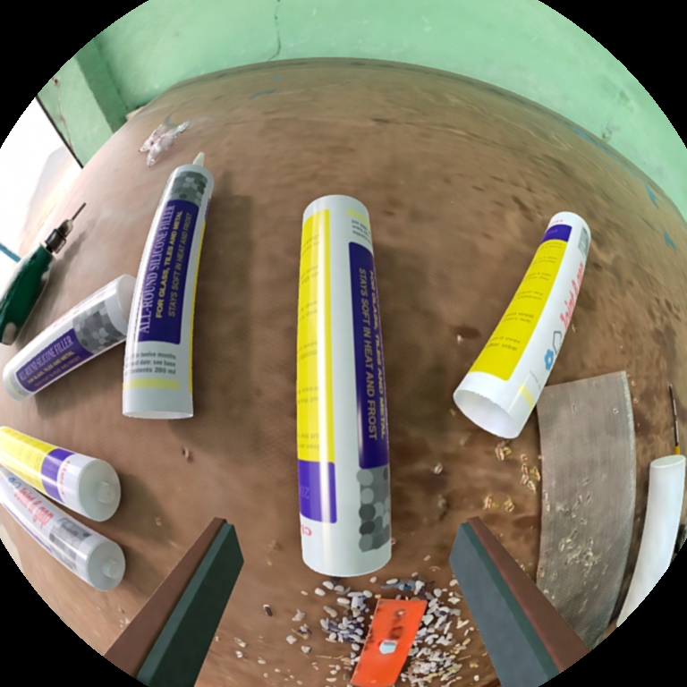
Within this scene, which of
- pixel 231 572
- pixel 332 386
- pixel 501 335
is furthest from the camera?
pixel 501 335

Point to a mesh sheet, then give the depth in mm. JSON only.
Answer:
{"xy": [570, 529], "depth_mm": 126}

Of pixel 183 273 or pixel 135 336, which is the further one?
pixel 183 273

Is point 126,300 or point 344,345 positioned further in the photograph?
point 126,300

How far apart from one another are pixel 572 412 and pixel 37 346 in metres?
0.453

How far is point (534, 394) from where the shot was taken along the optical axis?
0.122 metres

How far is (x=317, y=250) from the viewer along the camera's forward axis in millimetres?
149

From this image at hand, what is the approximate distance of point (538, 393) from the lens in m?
0.125

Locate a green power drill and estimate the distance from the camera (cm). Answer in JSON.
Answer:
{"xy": [42, 277], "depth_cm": 18.8}

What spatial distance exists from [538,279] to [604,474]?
0.597 ft

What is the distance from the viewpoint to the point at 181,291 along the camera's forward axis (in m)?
0.154

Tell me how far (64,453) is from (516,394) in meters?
0.307

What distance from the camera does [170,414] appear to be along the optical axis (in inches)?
6.30

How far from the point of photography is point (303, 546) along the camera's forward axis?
10.9 cm

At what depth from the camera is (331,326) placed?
0.131m

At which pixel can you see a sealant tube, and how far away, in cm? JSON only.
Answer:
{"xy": [165, 307], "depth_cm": 14.2}

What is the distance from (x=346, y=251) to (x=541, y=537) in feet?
0.801

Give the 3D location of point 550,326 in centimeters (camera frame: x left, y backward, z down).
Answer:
(-12.6, -13.2, -1.1)

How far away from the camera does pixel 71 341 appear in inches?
5.35

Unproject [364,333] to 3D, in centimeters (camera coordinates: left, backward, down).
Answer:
(-1.0, -13.4, -0.5)
